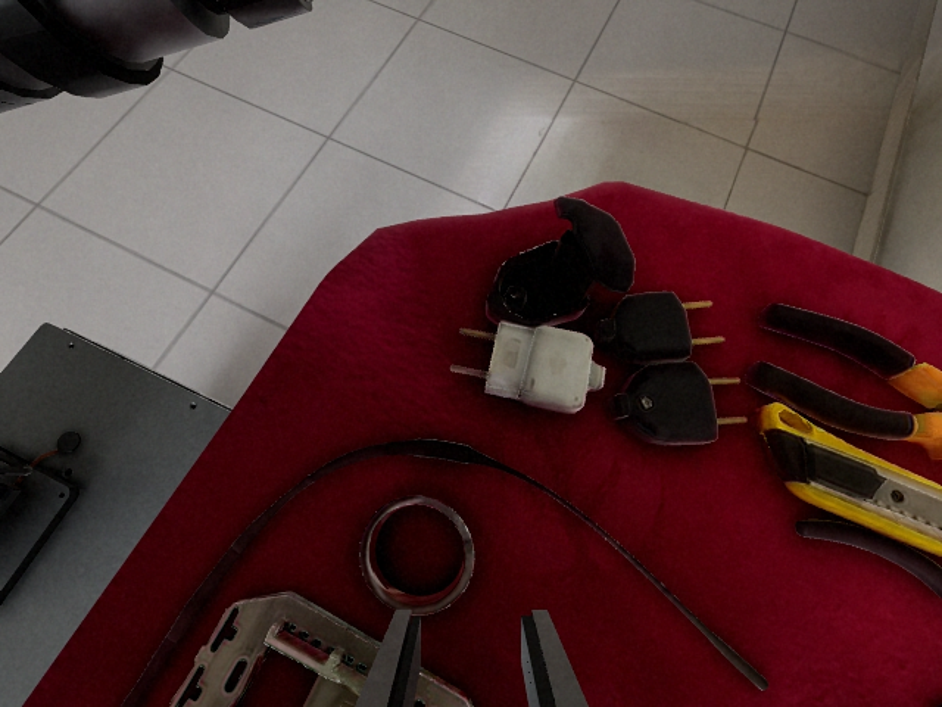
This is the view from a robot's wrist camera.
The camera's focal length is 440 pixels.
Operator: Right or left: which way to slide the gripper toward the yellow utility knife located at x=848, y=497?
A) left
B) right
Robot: B)
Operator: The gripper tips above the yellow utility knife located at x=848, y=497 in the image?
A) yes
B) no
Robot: B)
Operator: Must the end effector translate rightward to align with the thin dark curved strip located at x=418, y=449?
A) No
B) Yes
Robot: A)
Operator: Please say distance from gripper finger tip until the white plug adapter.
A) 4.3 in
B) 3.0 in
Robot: A)
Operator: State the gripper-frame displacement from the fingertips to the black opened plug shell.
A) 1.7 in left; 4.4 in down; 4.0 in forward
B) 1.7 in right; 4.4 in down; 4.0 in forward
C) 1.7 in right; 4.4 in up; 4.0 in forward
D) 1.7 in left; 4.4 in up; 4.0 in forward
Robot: C)
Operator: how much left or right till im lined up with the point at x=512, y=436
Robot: 0.8 in right.
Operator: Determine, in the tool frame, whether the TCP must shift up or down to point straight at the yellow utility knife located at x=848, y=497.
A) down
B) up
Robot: B)
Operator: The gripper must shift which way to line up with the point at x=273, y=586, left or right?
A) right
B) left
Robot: B)
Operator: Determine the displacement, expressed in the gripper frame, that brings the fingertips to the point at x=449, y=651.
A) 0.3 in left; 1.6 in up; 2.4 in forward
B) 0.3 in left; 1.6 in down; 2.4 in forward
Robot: B)
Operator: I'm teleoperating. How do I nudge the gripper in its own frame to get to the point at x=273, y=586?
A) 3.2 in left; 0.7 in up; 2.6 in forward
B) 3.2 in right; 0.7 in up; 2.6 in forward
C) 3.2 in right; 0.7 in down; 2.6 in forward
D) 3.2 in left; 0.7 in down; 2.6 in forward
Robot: D)
